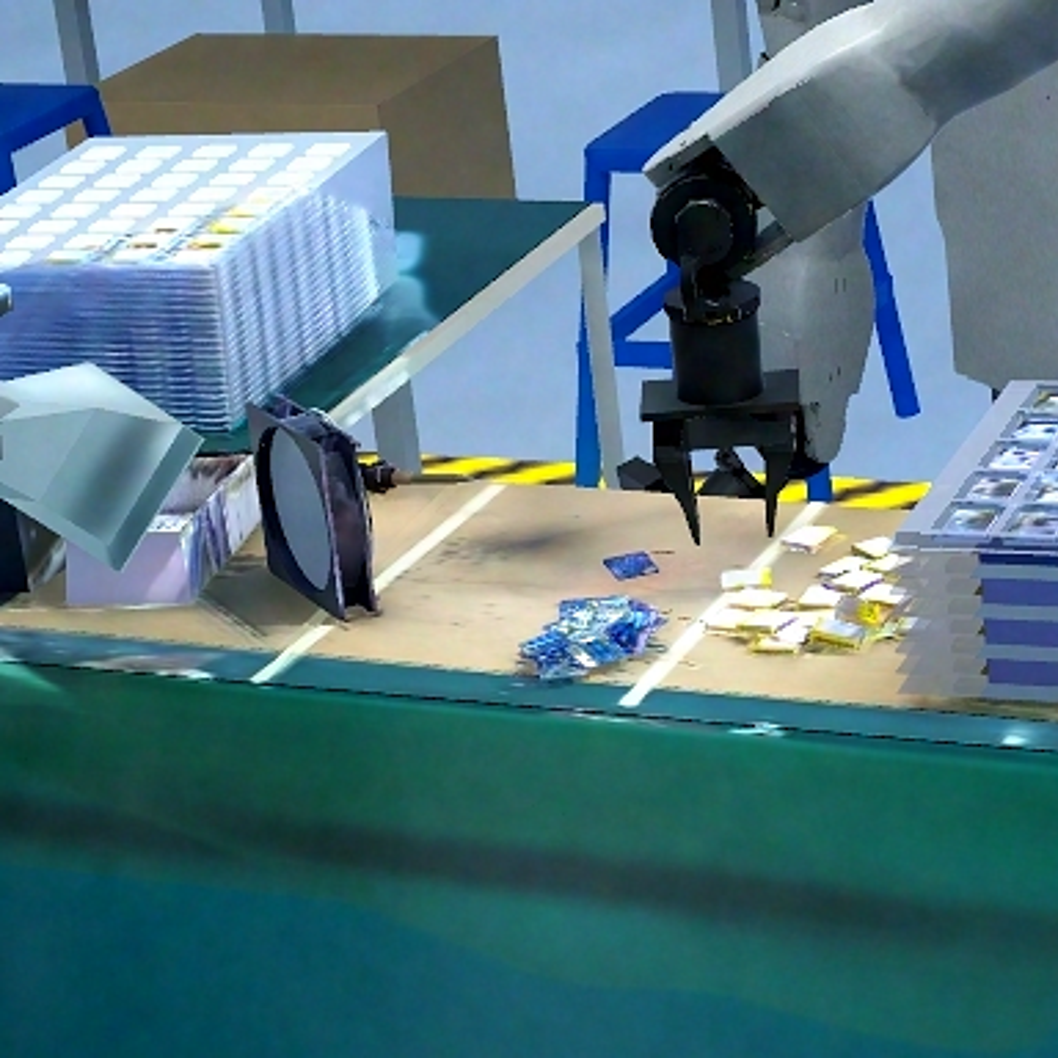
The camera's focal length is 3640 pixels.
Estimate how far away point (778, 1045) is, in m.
1.81
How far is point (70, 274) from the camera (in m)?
2.81
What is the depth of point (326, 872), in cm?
204.6
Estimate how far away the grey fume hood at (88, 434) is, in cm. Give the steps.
Physical size ~ 10.8 cm
Edge pixels: (36, 519), (121, 383)
Size in pixels = sqrt((121 - 36)**2 + (519 - 383)**2) = 160 px
Distance = focal length * physical size / size in pixels = 3640 * 10.8 / 160 = 245.7 cm
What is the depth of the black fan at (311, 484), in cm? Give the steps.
Physical size ~ 14.1 cm
Edge pixels: (300, 405), (330, 614)
Size in pixels = sqrt((330 - 300)**2 + (614 - 405)**2) = 211 px
Distance = focal length * physical size / size in pixels = 3640 * 14.1 / 211 = 243.2 cm
